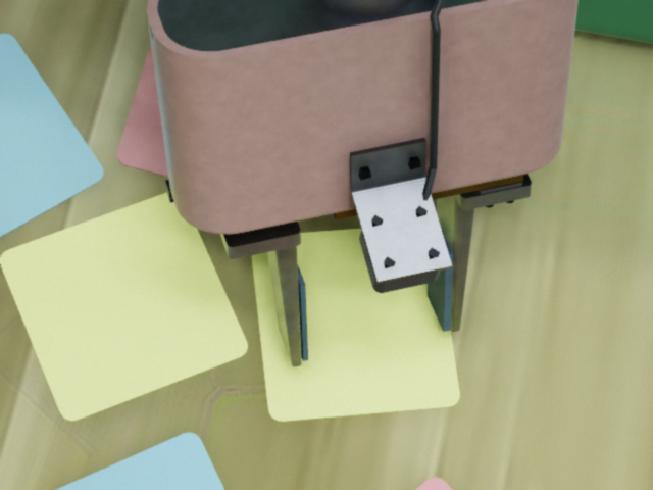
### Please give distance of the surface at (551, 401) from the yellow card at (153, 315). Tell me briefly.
approx 6.3 inches

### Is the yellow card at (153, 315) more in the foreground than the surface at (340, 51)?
no

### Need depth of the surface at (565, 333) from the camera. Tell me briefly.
It's about 31.3 inches away.

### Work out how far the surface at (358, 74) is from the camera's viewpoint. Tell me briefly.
25.9 inches or so.

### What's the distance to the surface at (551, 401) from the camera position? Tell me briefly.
Looks like 30.9 inches.

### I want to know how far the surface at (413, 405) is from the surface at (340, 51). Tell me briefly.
I'd say 7.2 inches.

